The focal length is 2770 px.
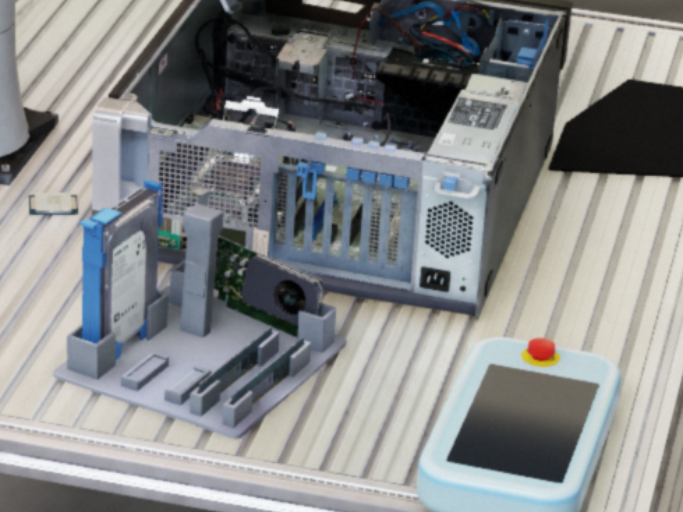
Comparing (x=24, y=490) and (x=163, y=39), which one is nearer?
(x=163, y=39)

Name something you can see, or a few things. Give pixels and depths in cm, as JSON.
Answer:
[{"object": "hard drive", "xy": [116, 268], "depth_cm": 267.0}, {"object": "cpu", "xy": [38, 201], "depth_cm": 300.6}, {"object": "expansion card", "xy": [255, 275], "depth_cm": 277.2}, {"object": "ram stick", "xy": [223, 374], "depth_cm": 267.1}, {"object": "black mat", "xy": [598, 141], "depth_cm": 321.6}, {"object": "grey parts holder", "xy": [206, 325], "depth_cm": 276.8}]

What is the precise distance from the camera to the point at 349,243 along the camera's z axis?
9.387ft

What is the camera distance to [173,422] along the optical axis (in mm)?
2638

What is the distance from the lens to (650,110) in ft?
10.816

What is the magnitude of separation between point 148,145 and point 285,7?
43.8 centimetres

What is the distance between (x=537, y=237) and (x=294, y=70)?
1.230ft

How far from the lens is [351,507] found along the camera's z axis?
2.540m

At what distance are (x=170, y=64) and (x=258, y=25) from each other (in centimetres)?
17.9

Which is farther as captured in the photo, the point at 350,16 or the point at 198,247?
the point at 350,16

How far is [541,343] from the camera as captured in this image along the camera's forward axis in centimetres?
268.1

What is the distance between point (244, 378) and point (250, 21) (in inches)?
25.27

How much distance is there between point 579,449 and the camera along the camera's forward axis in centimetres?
254.5

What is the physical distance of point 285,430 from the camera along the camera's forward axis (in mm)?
2635

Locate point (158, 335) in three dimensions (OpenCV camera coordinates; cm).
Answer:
(-18.3, 7.9, 276.8)

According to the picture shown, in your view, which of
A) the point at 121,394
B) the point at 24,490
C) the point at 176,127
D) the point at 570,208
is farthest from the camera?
the point at 24,490

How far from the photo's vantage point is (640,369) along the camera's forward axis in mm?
2772

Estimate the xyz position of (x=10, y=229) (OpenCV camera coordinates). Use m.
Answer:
(-0.353, -0.028, 2.957)
